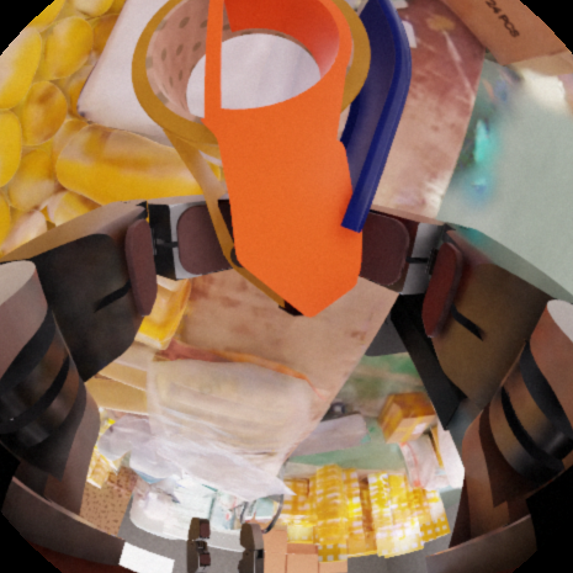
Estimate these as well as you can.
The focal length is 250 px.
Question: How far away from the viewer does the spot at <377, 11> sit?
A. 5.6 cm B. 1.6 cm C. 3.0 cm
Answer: A. 5.6 cm

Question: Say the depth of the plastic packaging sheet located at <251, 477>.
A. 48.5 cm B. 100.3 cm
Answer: A. 48.5 cm

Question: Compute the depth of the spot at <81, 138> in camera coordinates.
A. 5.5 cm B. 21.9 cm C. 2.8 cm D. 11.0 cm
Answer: B. 21.9 cm

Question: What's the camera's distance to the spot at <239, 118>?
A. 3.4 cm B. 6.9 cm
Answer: B. 6.9 cm

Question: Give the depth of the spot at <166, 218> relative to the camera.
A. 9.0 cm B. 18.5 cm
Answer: A. 9.0 cm

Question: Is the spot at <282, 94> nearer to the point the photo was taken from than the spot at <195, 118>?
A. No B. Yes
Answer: A. No

